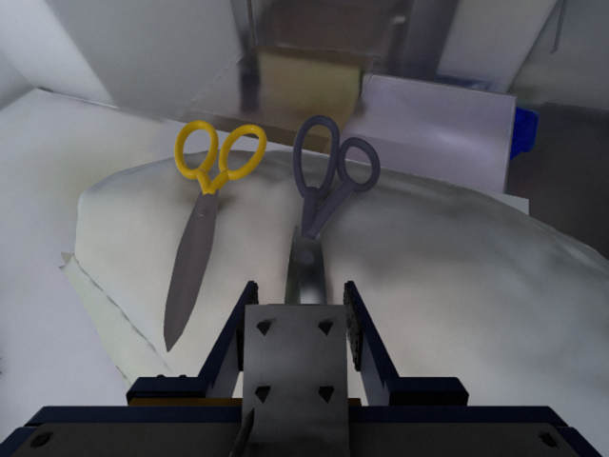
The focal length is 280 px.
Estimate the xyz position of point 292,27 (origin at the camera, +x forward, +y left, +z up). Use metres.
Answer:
(1.463, 0.062, 1.049)

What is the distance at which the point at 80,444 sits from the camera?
73 mm

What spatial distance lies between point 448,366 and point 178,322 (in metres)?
0.186

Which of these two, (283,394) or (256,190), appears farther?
(256,190)

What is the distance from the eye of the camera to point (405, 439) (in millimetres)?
74

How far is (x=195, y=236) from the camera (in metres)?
0.229

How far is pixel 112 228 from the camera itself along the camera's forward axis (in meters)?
0.283

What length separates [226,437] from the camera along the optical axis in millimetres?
75

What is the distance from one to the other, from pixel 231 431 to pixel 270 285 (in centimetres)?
15.0

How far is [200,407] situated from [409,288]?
17.3 centimetres

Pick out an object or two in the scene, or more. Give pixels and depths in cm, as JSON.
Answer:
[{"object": "yellow handled scissors", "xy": [202, 241], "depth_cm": 22.5}, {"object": "black handled scissors", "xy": [305, 242], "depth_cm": 22.3}]

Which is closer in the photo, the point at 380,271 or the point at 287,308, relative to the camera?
the point at 287,308

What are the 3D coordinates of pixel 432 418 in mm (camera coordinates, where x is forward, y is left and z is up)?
(80, -36, -54)

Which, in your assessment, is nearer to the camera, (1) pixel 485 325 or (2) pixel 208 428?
(2) pixel 208 428

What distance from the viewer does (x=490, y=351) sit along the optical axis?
189 mm

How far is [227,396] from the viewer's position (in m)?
0.121

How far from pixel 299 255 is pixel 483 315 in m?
0.138

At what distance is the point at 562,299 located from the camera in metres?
0.221
